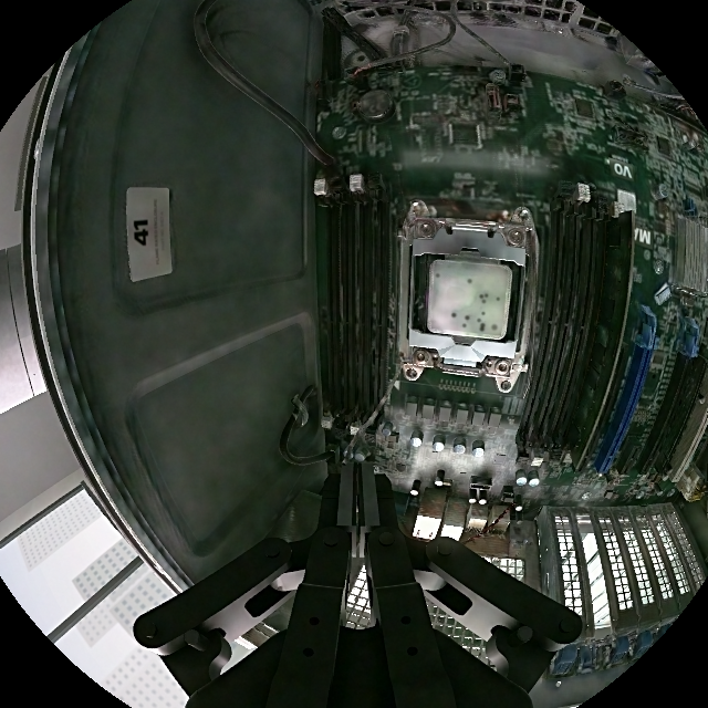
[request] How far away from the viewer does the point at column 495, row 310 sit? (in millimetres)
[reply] 133mm
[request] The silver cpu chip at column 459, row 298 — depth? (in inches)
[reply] 5.4in
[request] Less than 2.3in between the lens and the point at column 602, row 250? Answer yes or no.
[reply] no
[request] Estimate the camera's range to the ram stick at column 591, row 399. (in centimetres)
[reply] 11.4cm
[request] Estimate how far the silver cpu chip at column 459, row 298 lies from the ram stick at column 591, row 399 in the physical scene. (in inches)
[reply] 3.6in
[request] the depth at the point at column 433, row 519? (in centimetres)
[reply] 16.4cm
